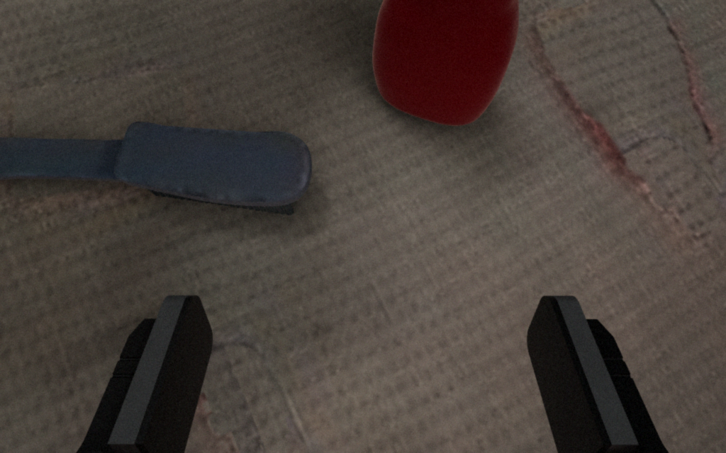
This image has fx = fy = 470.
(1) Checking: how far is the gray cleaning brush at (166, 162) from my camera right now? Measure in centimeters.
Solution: Roughly 25.4 centimeters.
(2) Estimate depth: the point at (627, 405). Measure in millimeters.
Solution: Roughly 96 millimeters.
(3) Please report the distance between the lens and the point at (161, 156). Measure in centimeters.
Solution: Roughly 25.5 centimeters.
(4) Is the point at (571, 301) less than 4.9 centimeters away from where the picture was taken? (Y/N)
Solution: N.
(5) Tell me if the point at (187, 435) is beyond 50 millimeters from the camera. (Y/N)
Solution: Y.
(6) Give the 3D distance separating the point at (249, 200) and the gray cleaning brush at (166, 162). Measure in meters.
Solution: Roughly 0.051 meters.
